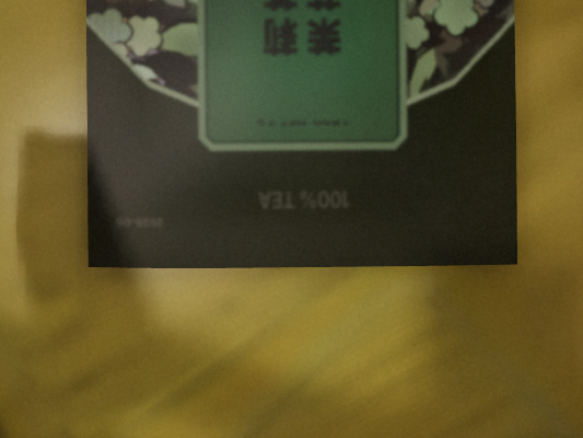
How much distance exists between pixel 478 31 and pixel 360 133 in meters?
0.03

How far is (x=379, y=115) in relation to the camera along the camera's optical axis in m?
0.15

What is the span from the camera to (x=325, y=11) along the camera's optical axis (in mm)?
149

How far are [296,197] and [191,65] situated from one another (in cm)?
3.1

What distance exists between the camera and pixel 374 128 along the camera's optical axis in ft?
0.49

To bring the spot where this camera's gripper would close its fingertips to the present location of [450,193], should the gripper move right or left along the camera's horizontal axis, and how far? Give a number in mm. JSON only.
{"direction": "right", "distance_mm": 29}

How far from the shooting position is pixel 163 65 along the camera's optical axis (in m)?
0.15

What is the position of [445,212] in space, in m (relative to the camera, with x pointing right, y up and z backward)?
(0.028, 0.001, -0.151)

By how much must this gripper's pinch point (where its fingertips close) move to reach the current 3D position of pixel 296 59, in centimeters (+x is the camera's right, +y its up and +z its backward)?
(0.1, 1.0, -1.9)

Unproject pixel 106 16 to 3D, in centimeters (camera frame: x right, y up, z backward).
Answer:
(-3.4, 3.7, -15.1)

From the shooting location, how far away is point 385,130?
0.15 m

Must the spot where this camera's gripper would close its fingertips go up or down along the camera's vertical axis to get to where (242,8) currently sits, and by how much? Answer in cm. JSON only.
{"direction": "up", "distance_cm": 1.9}

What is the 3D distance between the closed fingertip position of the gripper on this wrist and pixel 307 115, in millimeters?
20

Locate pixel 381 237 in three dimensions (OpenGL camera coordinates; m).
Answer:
(0.016, -0.003, -0.151)

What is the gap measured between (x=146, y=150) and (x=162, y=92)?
0.036ft

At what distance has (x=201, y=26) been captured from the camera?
14.9 cm

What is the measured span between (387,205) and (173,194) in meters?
0.04

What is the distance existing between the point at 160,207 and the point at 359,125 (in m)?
0.04

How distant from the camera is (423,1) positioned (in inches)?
5.91

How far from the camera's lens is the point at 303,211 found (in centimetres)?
15.1

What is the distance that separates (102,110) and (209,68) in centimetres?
2.1

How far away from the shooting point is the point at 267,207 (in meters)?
0.15
